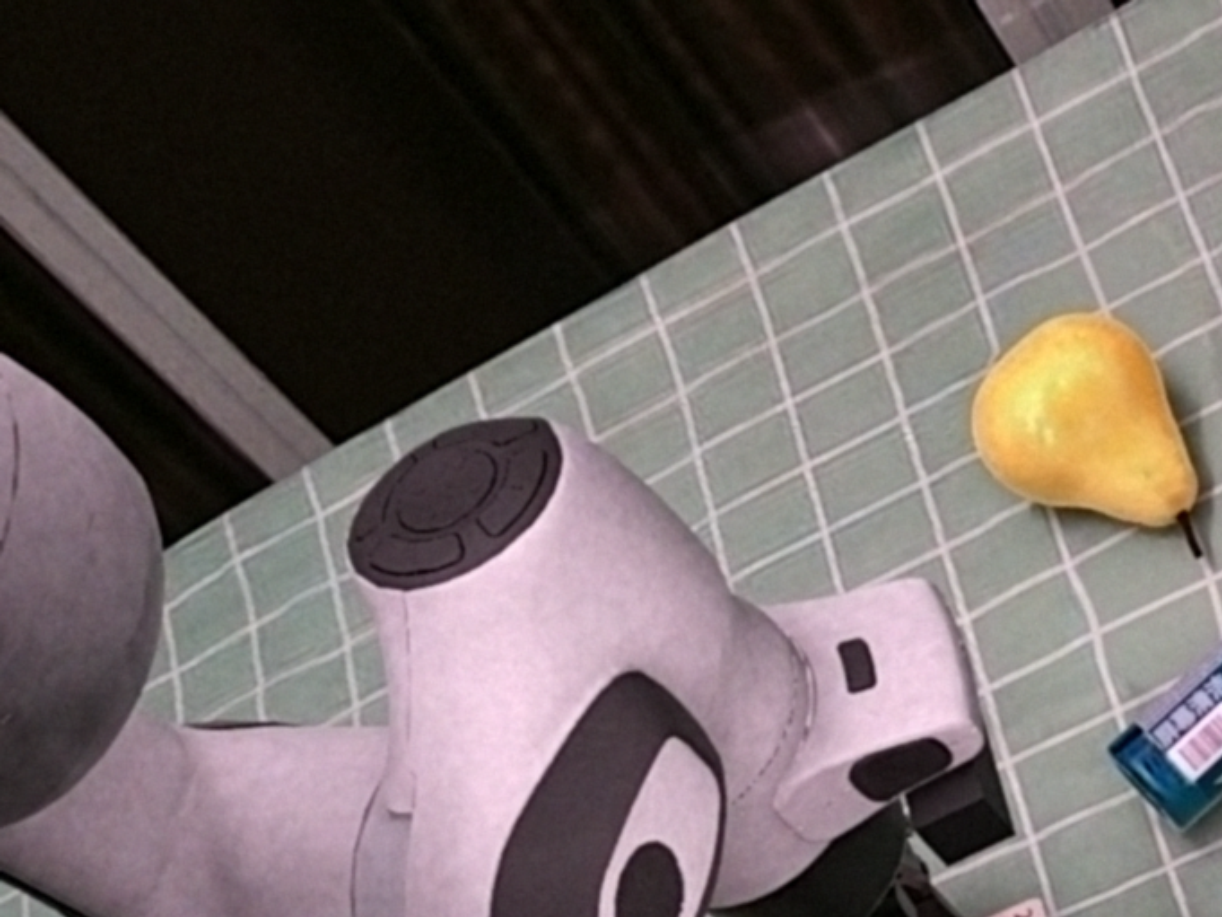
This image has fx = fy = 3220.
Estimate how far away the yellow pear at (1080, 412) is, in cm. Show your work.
Actual size ~ 8.3 cm
Edges: (985, 378), (1186, 450)
Apparent size = sqrt((1186 - 985)**2 + (450 - 378)**2) = 214 px
Depth = focal length * actual size / apparent size = 3220 * 8.3 / 214 = 124.9 cm
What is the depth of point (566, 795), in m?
0.894
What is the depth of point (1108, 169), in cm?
137.1
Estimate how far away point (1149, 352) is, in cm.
126.2
